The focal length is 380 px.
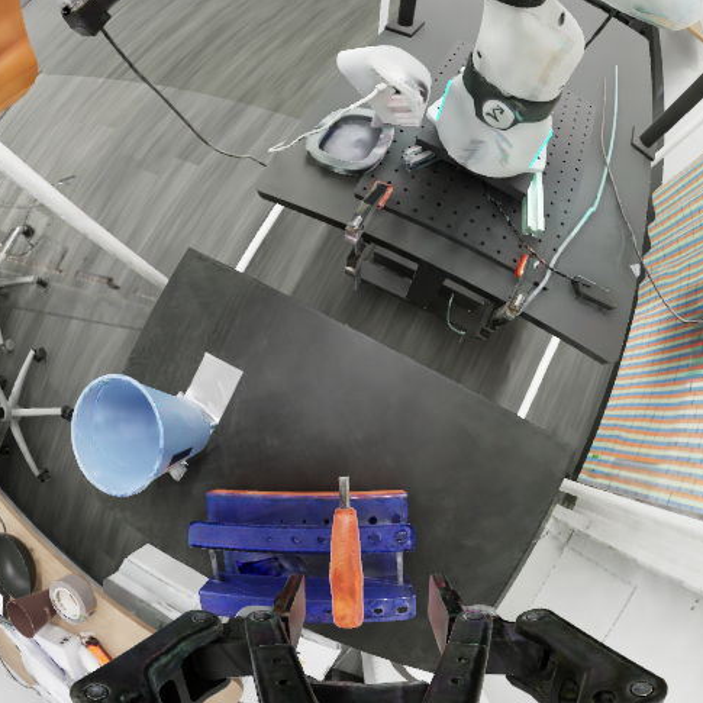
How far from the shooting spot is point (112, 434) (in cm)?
28.2

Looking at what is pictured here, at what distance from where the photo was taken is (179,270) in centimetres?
39.4

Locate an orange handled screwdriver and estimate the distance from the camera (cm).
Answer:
(348, 547), 18.5 cm

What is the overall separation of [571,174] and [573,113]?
0.539 feet

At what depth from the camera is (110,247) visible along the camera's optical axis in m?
0.681

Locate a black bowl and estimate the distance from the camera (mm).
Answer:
(16, 555), 559 mm

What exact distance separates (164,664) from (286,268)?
1.414 metres

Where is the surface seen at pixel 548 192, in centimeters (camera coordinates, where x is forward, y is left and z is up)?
(48.9, -29.9, 24.8)

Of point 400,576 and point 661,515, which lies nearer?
point 400,576

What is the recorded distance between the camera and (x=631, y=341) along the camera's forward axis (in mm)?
1221

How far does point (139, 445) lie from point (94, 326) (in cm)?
142.2

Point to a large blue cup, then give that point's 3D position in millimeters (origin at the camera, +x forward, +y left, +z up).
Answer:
[160,425], at (235, 133, -50)

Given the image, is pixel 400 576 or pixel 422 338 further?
pixel 422 338

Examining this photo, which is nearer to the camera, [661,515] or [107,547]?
[661,515]

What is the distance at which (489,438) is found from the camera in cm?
36.5

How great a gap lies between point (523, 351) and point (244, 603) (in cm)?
134.8

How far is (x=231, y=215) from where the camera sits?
1447mm

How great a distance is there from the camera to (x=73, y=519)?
125.6 centimetres

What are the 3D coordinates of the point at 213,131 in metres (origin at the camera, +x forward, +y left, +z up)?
(1.521, 0.665, 1.060)

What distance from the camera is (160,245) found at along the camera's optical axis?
4.697ft
